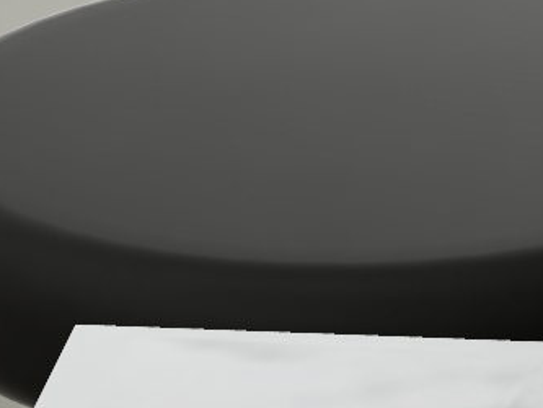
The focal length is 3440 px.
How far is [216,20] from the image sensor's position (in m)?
1.19

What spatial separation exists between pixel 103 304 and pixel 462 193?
0.12 metres

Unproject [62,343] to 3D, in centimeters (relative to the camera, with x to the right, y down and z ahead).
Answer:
(-6.1, 4.1, 100.0)

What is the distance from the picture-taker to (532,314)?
976 millimetres

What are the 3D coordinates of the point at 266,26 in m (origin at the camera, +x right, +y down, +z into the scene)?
(-0.002, -0.061, 1.182)

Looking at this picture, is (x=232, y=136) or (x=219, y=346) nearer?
(x=219, y=346)

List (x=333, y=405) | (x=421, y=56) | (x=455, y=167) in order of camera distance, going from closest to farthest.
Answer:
(x=333, y=405) → (x=455, y=167) → (x=421, y=56)

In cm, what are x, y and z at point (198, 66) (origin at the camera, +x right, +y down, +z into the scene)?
(-2.4, -4.6, 114.6)

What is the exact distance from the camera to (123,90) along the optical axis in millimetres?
1126

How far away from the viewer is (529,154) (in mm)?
1060

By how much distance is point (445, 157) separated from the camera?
3.475 ft

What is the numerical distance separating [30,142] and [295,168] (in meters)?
0.09

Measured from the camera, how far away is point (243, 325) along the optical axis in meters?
0.97

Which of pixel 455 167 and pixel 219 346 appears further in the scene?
pixel 455 167

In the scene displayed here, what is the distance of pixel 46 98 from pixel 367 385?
23.51 inches

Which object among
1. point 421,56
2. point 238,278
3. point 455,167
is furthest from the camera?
point 421,56

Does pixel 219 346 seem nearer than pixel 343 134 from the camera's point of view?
Yes

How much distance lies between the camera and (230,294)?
3.210 feet

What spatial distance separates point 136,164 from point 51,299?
0.08 metres

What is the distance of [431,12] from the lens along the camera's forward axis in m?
1.19

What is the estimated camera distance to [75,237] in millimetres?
1009

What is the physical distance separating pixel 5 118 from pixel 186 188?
0.09 m

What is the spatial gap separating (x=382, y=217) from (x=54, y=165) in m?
0.11
